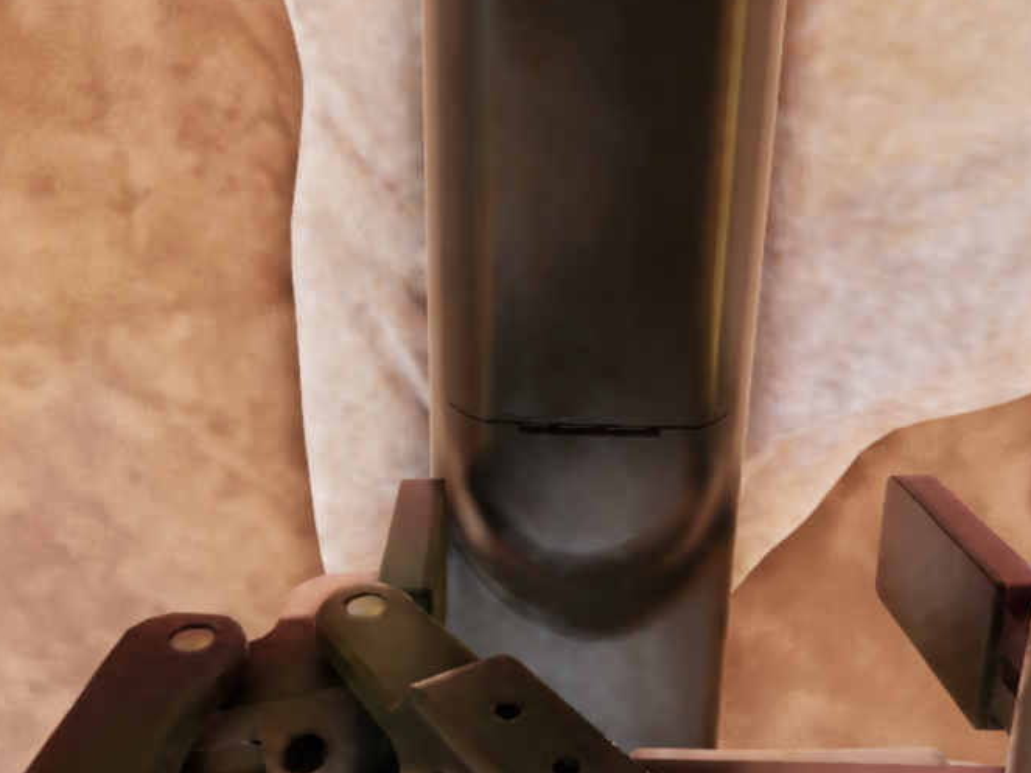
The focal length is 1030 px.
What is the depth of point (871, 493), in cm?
20.7
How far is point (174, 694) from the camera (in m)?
0.10
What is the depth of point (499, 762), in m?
0.09
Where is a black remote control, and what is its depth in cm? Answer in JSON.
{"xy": [607, 601], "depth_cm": 16.5}
